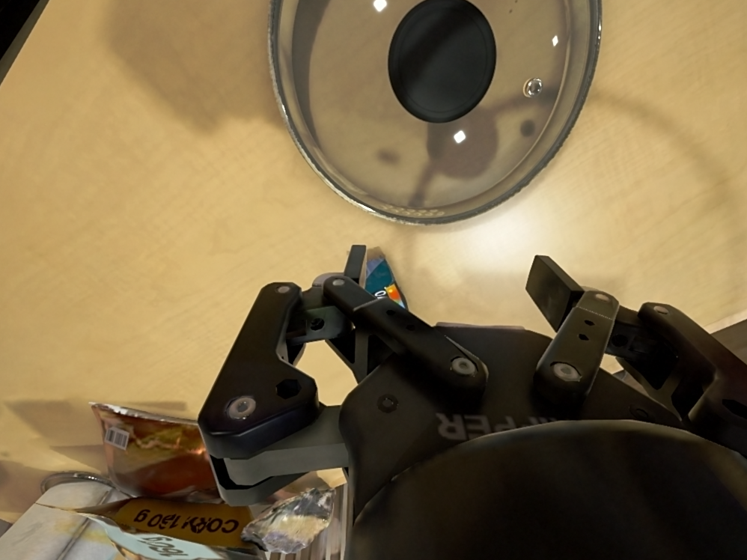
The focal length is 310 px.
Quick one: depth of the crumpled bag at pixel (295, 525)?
40.4 centimeters
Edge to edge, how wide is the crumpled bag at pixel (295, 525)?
7.0 centimeters
